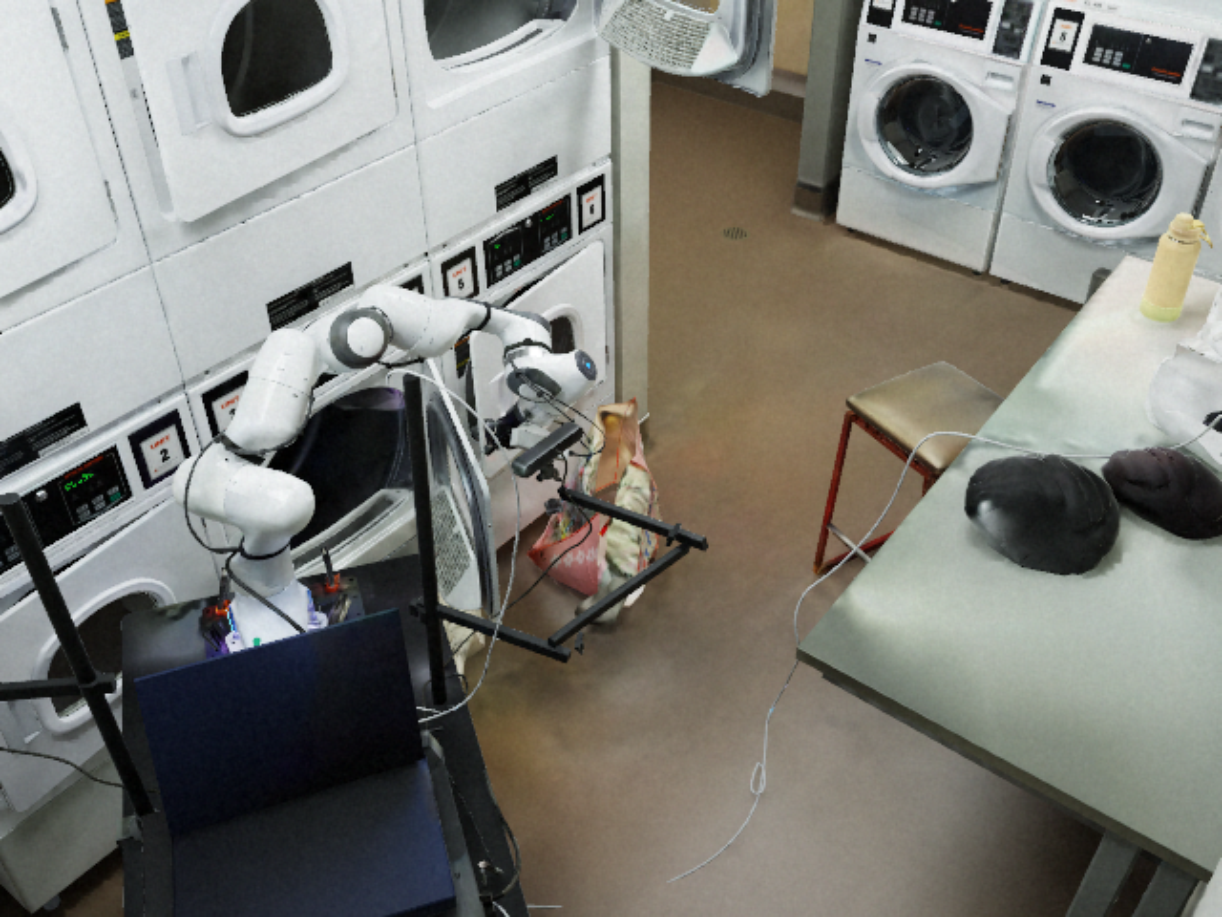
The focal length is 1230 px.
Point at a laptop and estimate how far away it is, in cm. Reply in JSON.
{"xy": [272, 820], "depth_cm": 189.0}
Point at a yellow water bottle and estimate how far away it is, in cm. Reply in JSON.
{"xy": [1173, 258], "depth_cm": 284.5}
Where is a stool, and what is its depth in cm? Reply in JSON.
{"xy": [927, 404], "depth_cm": 318.7}
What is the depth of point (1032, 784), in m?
1.942
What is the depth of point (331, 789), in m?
1.934
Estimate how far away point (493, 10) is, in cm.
319.4
